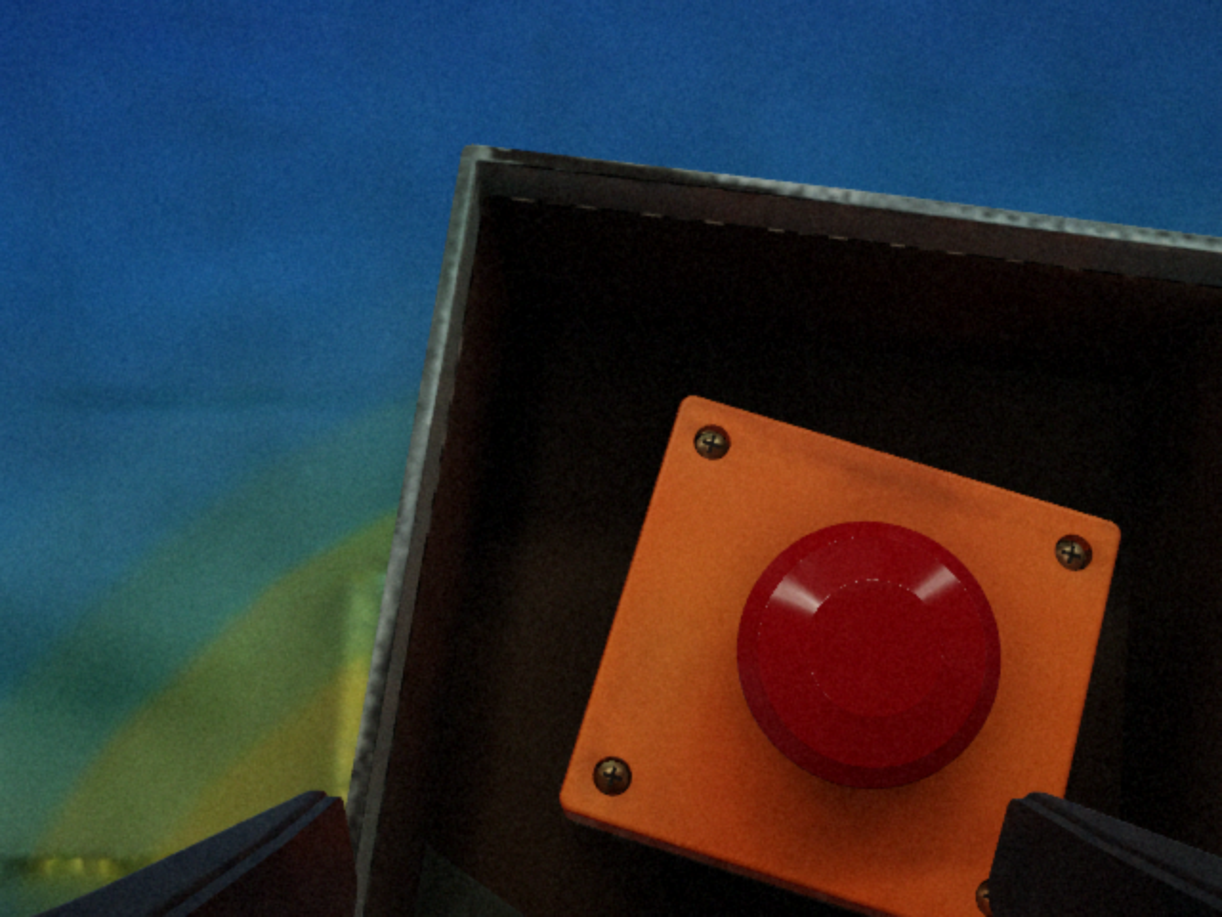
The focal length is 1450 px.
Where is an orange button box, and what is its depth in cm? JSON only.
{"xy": [904, 614], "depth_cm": 21.7}
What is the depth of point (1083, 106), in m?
0.34
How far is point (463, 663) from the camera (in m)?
0.30
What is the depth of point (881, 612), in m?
0.22
